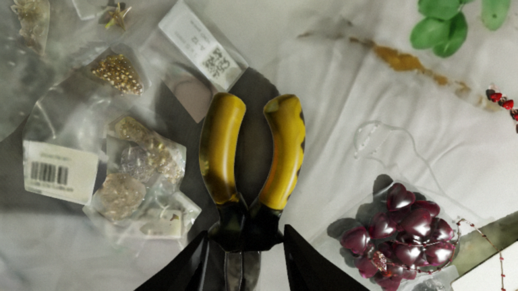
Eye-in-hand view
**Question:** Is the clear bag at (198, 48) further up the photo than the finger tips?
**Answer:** Yep.

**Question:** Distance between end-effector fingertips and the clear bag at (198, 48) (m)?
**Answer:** 0.109 m.

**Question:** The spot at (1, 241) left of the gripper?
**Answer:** Yep.

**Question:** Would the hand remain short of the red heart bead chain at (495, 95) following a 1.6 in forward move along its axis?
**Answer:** Nope.

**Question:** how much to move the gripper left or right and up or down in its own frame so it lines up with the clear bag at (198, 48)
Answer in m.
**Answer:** The gripper should go 0.024 m to the left and 0.103 m up.

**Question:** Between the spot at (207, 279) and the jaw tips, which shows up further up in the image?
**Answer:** In the image, the jaw tips appear further up.

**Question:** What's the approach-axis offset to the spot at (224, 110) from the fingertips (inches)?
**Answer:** Around 0.2 in to go.

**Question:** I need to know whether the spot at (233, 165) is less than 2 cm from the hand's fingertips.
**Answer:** Nope.

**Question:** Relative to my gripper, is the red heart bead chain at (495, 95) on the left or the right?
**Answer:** Right, as far as I can tell.

